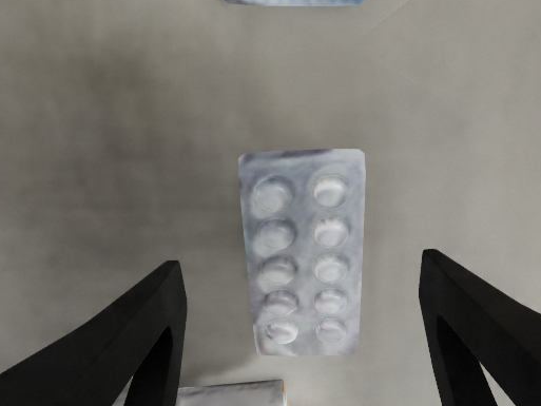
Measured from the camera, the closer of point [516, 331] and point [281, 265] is point [516, 331].
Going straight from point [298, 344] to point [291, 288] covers 1 in.
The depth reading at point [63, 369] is 3 in.
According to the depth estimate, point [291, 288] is 6 in from the camera.
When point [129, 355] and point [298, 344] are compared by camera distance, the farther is point [298, 344].
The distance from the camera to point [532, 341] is 3 in.
